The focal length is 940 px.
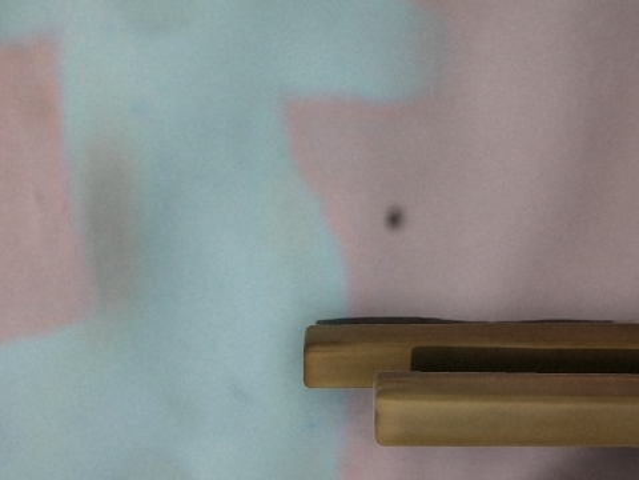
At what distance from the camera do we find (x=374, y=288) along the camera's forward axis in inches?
4.96

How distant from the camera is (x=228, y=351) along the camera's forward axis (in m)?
0.129

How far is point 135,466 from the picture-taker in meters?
0.134

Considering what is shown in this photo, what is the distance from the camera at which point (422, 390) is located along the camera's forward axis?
10.7 centimetres

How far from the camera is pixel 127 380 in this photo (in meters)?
0.132

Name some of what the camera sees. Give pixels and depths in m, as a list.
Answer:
- tan bamboo chopstick [609, 423]: 0.107 m

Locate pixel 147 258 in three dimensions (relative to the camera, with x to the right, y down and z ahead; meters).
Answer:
(-0.023, 0.002, 0.126)

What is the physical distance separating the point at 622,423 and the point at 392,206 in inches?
1.54

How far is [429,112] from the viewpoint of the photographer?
0.119 meters

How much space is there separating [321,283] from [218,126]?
2.5 cm

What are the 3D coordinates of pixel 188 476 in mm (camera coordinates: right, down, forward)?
(-19, 33, 134)

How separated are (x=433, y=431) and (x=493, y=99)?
0.137ft

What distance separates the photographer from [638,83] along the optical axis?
4.48 inches

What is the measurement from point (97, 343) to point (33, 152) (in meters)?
0.027

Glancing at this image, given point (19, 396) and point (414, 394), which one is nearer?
point (414, 394)

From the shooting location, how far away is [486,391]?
4.21 inches
